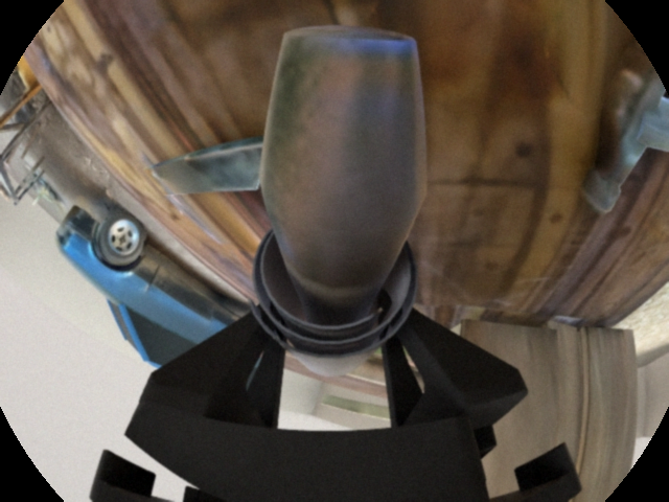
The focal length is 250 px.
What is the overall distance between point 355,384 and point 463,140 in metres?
0.24

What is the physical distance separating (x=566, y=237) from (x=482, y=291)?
113 mm

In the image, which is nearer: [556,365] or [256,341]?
[256,341]

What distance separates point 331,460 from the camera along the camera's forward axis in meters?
0.03

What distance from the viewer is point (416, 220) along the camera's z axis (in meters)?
0.18

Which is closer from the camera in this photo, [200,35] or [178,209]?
[200,35]

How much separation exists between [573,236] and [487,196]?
9.2cm

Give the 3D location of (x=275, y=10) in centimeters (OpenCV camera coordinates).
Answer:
(-2.8, -11.2, 7.9)

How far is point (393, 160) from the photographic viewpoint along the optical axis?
39mm

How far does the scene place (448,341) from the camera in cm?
6.1

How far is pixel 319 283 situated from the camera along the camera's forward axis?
0.07 meters

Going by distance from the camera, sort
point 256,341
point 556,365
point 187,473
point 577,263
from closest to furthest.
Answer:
point 187,473, point 256,341, point 577,263, point 556,365

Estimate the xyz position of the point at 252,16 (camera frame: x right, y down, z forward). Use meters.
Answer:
(-0.040, -0.114, 0.081)

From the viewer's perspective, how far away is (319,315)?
0.313 ft

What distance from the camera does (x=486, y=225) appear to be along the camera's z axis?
0.531 ft

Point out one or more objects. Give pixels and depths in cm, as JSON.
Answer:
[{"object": "brown cylinder", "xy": [345, 82], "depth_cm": 2.9}]

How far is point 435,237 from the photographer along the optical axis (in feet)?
0.62

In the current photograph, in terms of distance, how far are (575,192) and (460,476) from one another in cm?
17.6
